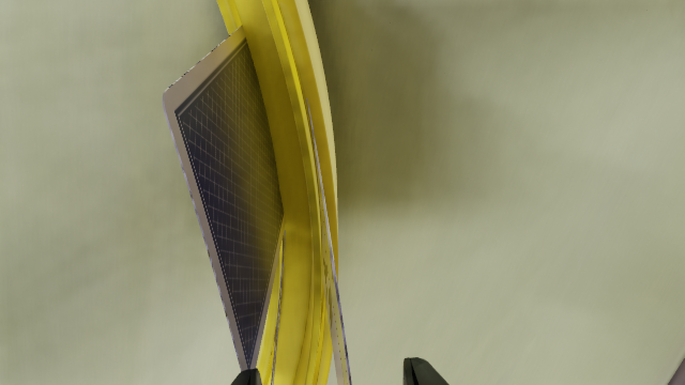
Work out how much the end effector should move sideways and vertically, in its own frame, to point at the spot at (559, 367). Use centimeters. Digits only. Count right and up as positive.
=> (10.6, -9.6)
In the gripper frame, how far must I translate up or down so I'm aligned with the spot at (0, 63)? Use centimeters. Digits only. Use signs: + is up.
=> 4.1
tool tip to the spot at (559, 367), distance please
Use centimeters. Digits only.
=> 17.7
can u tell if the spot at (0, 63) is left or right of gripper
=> left
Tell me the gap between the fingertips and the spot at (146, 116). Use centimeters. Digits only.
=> 12.2
